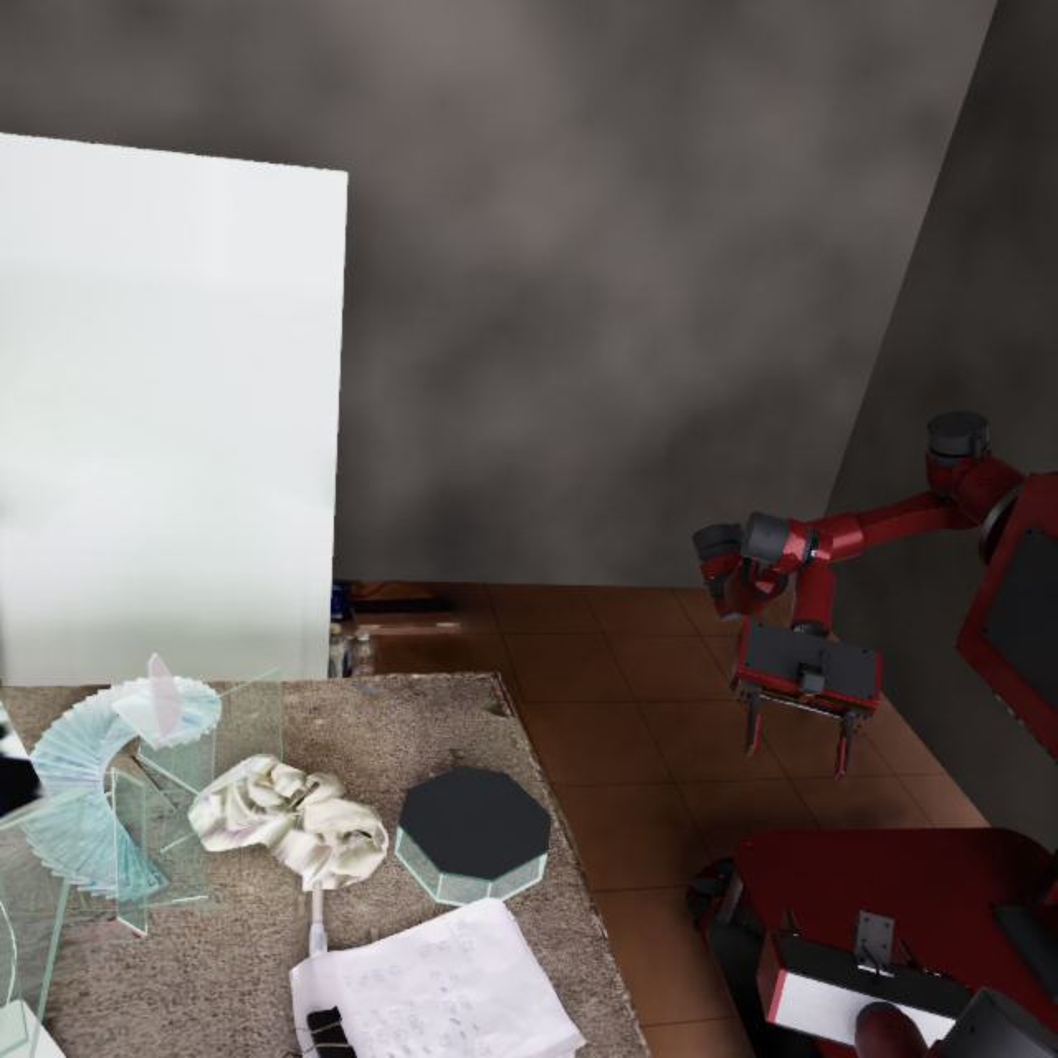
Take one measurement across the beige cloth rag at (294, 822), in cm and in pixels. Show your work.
Real size ~ 16.8 cm
Edge pixels: (221, 792), (381, 859)
Apparent size = sqrt((381 - 221)**2 + (859 - 792)**2) = 173 px
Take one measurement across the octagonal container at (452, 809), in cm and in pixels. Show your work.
Real size ~ 14.7 cm
Edge pixels: (398, 824), (548, 851)
Apparent size = sqrt((548 - 398)**2 + (851 - 824)**2) = 152 px
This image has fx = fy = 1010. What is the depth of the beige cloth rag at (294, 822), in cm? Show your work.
Distance = focal length * real size / apparent size = 1010 * 16.8 / 173 = 98.1 cm
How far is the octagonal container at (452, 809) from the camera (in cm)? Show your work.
Distance = focal length * real size / apparent size = 1010 * 14.7 / 152 = 97.7 cm
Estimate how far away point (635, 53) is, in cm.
228.3
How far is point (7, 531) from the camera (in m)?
1.769
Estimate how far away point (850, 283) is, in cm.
268.5
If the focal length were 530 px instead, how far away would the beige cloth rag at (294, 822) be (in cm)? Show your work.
Distance = focal length * real size / apparent size = 530 * 16.8 / 173 = 51.5 cm
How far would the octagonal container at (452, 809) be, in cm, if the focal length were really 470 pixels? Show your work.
Distance = focal length * real size / apparent size = 470 * 14.7 / 152 = 45.5 cm
